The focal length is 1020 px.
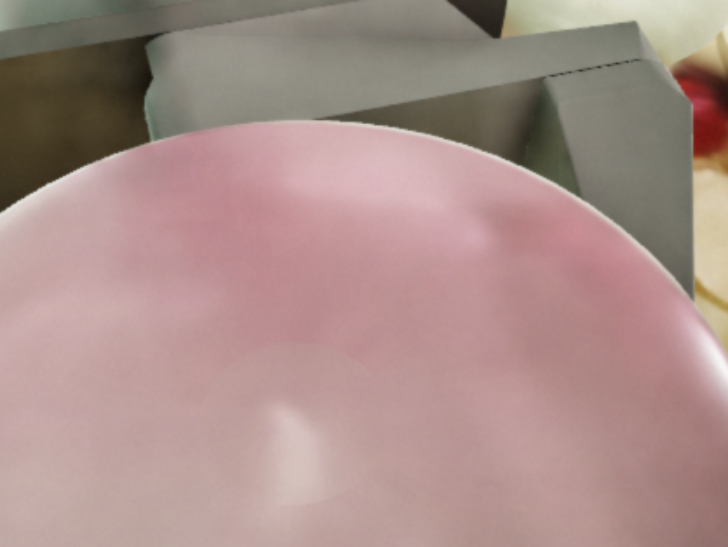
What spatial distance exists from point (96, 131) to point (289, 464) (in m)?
0.08

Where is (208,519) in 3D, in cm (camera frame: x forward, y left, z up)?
(7.9, 1.2, -1.9)

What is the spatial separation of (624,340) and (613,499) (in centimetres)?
1.6

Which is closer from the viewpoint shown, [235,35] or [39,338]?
[39,338]

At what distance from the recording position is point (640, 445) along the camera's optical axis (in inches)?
3.33

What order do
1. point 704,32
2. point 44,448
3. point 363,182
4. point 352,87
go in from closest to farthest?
point 44,448 → point 363,182 → point 352,87 → point 704,32

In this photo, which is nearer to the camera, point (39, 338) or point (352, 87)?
point (39, 338)

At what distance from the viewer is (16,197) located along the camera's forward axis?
0.514ft

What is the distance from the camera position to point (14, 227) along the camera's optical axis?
0.326 feet

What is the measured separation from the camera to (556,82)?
0.449 feet

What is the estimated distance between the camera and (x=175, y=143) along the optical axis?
10.8 centimetres

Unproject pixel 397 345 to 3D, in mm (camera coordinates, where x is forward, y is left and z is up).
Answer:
(91, -3, -6)

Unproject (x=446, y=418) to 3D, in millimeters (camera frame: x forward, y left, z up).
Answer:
(86, -7, -12)

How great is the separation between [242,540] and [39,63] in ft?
0.28

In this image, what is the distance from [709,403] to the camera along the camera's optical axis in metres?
0.09

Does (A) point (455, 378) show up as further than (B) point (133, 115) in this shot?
No

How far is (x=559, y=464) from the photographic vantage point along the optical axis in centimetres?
8.3

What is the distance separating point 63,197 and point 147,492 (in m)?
0.04

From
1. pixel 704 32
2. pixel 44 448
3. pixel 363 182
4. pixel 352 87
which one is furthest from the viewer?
pixel 704 32

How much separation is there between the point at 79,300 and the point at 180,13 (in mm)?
63

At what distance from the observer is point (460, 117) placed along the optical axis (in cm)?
13.9

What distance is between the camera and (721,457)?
3.31 inches
